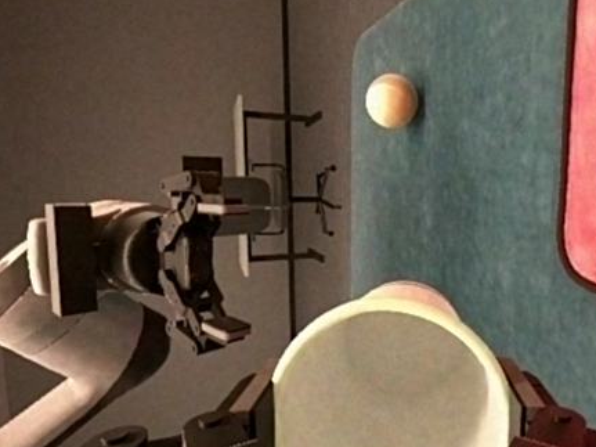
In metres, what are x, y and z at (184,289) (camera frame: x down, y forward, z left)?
(0.057, 0.389, 0.076)

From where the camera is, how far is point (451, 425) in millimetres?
155

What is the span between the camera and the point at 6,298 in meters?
0.47

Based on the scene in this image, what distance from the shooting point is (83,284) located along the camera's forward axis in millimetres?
417

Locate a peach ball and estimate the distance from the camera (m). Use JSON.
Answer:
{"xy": [393, 93], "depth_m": 0.500}

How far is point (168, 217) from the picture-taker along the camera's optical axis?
15.93 inches

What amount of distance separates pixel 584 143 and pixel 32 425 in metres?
0.58

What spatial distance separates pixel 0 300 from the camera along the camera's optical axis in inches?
18.47

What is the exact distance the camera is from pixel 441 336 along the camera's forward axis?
188mm

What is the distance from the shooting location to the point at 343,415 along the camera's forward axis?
0.562ft

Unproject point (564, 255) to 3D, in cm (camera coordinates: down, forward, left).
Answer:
(2.4, 27.2, -20.6)

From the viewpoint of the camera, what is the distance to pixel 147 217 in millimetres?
427

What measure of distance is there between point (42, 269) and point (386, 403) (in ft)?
1.10
